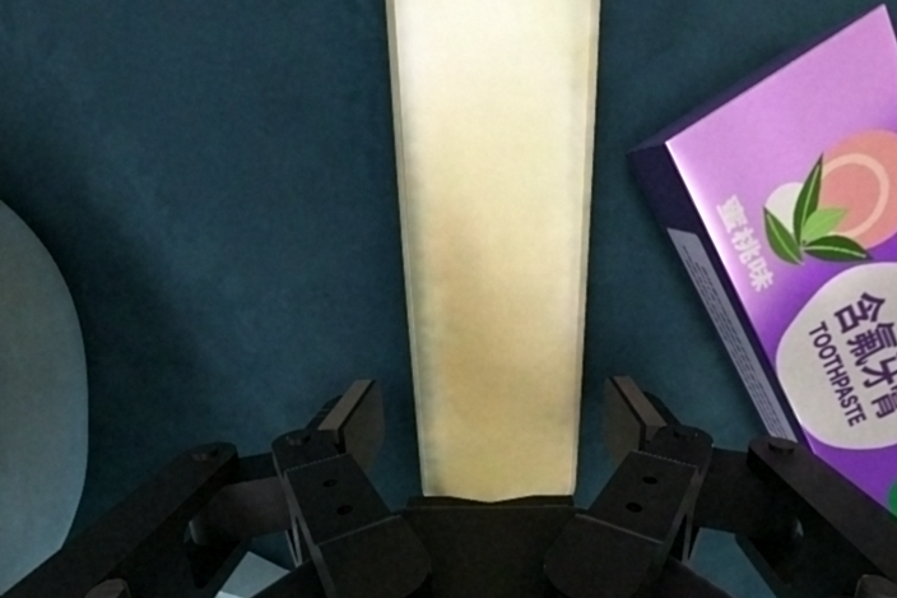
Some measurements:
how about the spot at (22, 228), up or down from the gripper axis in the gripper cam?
Up.
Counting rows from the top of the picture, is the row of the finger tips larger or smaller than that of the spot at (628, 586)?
Smaller.
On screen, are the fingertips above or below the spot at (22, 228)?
Below.
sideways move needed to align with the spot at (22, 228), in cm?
Left 14.9 cm.
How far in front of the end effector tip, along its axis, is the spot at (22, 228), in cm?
1.0 cm.
